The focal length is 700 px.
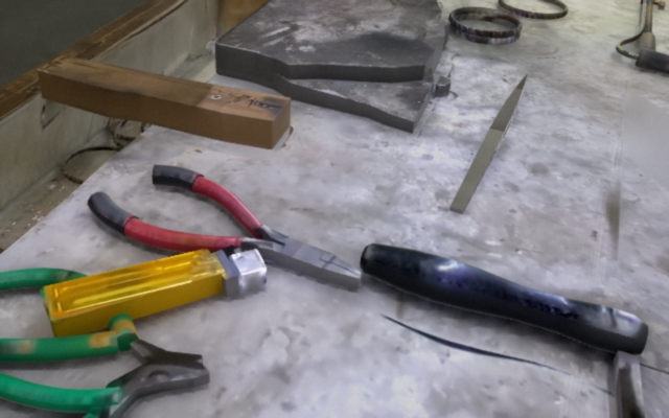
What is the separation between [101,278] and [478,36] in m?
0.40

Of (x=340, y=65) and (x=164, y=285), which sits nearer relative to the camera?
(x=164, y=285)

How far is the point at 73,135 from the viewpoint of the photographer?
2.140ft

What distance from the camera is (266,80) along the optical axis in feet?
1.57

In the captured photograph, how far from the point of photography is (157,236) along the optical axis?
32.0 centimetres

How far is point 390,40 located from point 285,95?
0.10 m

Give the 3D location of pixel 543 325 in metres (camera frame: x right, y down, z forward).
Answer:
(0.086, 0.048, 0.289)

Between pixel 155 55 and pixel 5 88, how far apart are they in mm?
217

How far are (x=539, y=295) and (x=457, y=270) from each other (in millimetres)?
35

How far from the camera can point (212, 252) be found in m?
0.32

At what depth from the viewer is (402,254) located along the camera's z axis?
30.5 centimetres

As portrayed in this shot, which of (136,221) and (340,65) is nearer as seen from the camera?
(136,221)

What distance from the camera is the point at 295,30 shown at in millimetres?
512

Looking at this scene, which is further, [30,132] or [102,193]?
[30,132]

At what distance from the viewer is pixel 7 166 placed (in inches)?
22.15

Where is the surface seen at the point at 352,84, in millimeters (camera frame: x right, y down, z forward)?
(12, -83, 468)

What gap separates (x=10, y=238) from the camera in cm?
55.2
